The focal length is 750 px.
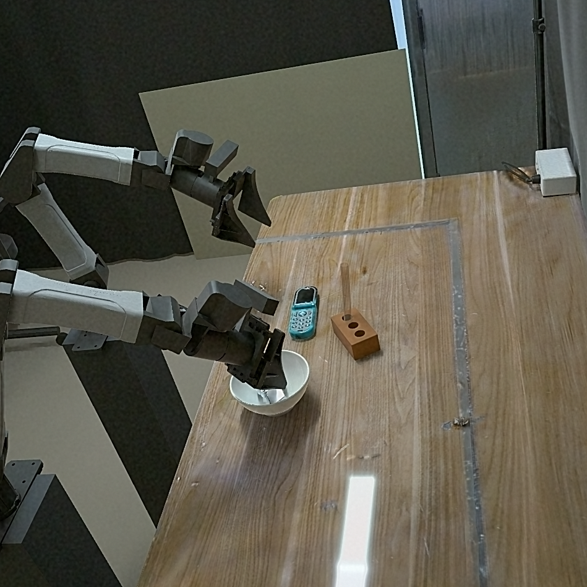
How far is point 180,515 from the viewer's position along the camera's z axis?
1162mm

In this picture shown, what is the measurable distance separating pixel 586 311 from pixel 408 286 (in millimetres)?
342

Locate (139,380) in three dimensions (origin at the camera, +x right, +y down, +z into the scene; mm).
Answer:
(-339, 192, 1651)

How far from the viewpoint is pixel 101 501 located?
94.98 inches

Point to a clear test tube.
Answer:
[348, 306]

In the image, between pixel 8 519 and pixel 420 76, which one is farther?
pixel 420 76

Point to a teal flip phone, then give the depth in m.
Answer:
(300, 329), 1.444 m

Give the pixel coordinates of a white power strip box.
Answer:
(551, 179)

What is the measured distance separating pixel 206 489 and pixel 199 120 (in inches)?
85.10

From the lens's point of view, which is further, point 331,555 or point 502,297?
point 502,297

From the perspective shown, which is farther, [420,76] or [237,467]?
[420,76]

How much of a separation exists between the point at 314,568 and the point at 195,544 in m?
0.19

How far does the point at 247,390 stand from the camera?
1321 mm

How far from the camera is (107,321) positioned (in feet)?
3.52

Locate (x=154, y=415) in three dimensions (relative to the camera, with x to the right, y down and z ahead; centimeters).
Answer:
(-31.7, 28.0, 171.4)

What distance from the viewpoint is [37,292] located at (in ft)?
3.38

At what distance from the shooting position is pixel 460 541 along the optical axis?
102.1 cm

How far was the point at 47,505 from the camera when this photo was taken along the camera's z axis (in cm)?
126.9

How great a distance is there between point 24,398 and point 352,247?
1.81 meters

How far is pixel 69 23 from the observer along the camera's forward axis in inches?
115.36

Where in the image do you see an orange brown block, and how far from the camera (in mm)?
(352, 329), 1378 mm
